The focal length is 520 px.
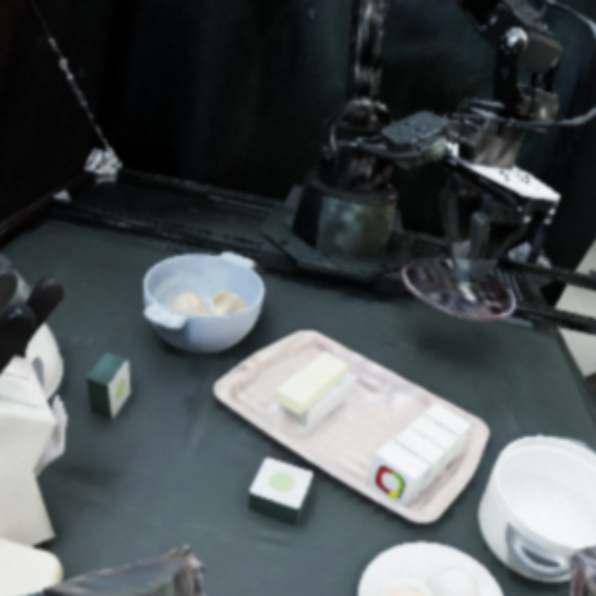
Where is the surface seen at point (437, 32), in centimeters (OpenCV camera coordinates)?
(20.4, -42.2, 73.4)

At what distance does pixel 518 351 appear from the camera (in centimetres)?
59.5

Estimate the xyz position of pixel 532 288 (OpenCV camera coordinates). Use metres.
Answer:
(0.365, -0.015, 0.762)

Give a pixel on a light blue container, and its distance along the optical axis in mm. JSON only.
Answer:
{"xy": [176, 282], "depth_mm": 554}

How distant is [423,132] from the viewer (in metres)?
0.390

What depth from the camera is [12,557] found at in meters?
0.182

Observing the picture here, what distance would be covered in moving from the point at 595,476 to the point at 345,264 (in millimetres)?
377

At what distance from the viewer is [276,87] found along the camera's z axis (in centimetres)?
77.8

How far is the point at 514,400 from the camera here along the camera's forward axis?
50.8 cm

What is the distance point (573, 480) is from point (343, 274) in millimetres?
350

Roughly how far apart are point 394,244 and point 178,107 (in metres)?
0.417

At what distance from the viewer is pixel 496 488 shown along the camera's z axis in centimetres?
32.6

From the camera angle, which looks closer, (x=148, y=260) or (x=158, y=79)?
(x=148, y=260)

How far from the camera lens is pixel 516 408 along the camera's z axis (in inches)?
19.56

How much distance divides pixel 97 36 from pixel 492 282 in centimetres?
68.0

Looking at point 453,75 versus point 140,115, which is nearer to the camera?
point 453,75

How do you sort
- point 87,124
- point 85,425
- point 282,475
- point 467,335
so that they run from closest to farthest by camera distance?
point 282,475
point 85,425
point 467,335
point 87,124

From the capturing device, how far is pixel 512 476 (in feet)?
1.272
